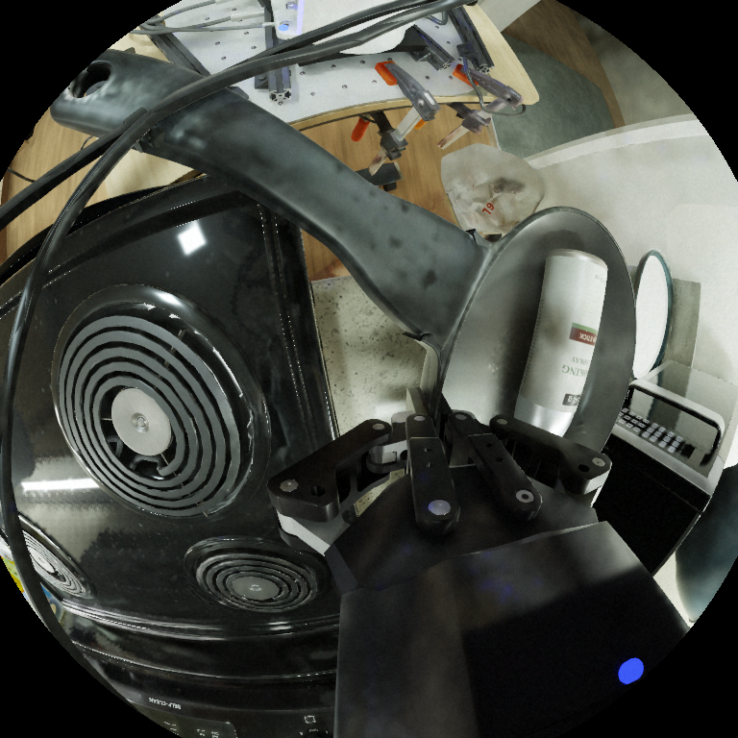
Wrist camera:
Question: Estimate the camera's range to the cooking spray can near <556, 385>. In meters, please.
Answer: 0.176 meters

Question: Going by depth from the camera, is the white plastic bag near <504, 193> the nearer one relative to the surface at <504, 139>?
Answer: yes

Question: What distance is the surface at <185, 280> from the camera at in meters?
Answer: 0.167 meters

Question: Is the surface at <161, 546> less than 0.4 meters from the camera?
Answer: yes

Question: Estimate how far the cooking spray can near <556, 385> lies from the white plastic bag near <504, 193> in the physical scene. In meters, please.
Answer: 0.994 meters

